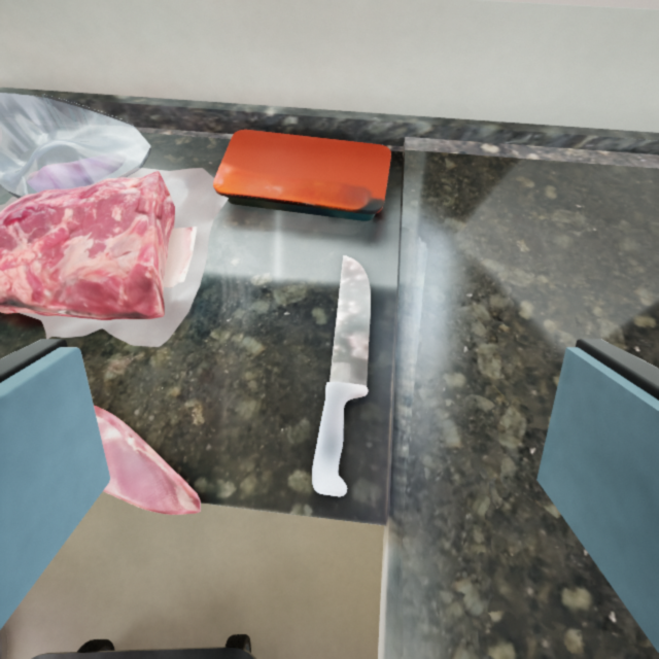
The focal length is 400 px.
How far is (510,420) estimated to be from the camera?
0.471 meters

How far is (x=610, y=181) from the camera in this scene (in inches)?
25.24

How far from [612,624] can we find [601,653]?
2.8 cm

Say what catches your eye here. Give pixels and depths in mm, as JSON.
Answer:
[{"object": "orange rectangular container", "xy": [360, 217], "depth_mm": 618}, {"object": "raw red meat slab", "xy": [108, 252], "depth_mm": 530}, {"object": "white wrapping", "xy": [180, 286], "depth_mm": 573}, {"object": "white handled kitchen knife", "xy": [349, 354], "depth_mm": 521}]

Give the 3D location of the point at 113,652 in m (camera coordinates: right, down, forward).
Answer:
(-0.452, 0.676, 0.829)

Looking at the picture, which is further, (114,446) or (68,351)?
(114,446)

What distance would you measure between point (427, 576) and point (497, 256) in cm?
42.3

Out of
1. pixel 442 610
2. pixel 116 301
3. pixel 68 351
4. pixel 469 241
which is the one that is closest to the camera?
pixel 68 351

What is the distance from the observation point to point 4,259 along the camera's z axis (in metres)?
0.524

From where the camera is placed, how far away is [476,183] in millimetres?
641

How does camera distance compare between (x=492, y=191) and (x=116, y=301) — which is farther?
(x=492, y=191)

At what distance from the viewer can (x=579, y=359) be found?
64mm

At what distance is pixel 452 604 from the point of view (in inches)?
15.39

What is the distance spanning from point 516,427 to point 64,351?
49.4 centimetres

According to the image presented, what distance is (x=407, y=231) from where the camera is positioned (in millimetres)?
598

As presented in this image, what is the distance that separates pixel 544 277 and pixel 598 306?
79 mm

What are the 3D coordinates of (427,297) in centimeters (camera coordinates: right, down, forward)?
(13.6, -4.5, 54.7)

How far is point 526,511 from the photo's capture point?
428 mm
